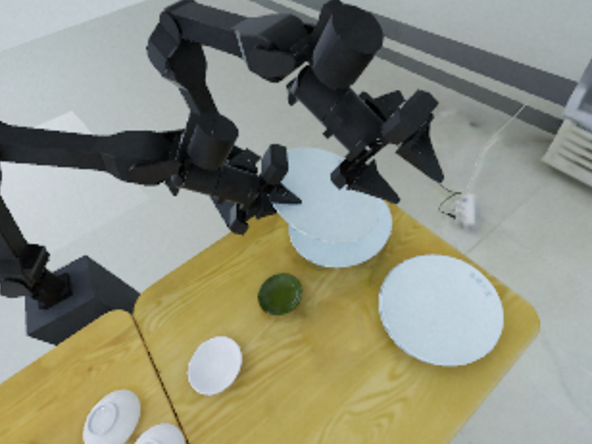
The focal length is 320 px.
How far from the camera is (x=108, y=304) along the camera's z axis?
79.8 centimetres

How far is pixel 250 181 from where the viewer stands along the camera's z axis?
53.4 cm

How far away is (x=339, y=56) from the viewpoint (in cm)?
31.3

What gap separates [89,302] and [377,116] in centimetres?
73.5

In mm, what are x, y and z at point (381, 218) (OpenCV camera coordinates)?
(196, -9, 699)

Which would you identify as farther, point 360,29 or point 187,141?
point 187,141

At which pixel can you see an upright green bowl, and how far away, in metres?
(287, 296), 0.644 metres

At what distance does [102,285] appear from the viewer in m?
0.828

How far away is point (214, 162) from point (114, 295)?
1.881 ft

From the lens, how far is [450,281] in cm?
56.7

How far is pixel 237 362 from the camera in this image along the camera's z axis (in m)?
0.577

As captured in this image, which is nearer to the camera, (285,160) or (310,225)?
(285,160)

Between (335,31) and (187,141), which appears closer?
(335,31)

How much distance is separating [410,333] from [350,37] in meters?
0.455

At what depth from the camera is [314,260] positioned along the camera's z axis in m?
0.663

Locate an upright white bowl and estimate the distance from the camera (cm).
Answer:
[206,377], 58.1 cm

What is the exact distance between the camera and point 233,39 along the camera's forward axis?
0.412 metres

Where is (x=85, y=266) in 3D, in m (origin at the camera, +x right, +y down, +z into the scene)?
(-0.494, 0.105, 0.820)

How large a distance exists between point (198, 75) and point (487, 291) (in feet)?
2.101
